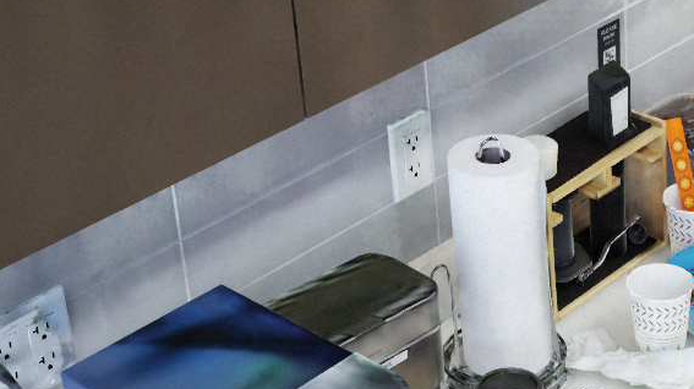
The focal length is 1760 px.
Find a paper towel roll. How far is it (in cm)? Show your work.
Location: (508, 301)
Endpoints: (455, 258), (545, 250)
Size in pixels = √((545 - 455)² + (258 - 250)²) = 90 px
True size ≈ 11.0 cm
Distance = focal length × true size / size in pixels = 1760 × 11.0 / 90 = 215.1 cm
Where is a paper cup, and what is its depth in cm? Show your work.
Location: (664, 321)
Endpoints: (631, 308), (690, 305)
Size in pixels = √((690 - 631)² + (308 - 305)²) = 59 px
True size ≈ 7.4 cm
Distance = focal length × true size / size in pixels = 1760 × 7.4 / 59 = 220.7 cm
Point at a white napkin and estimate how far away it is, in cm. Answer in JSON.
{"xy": [619, 363], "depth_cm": 221.9}
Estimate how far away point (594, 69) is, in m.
2.50
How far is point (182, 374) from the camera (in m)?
1.72
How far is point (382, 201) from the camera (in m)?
2.23
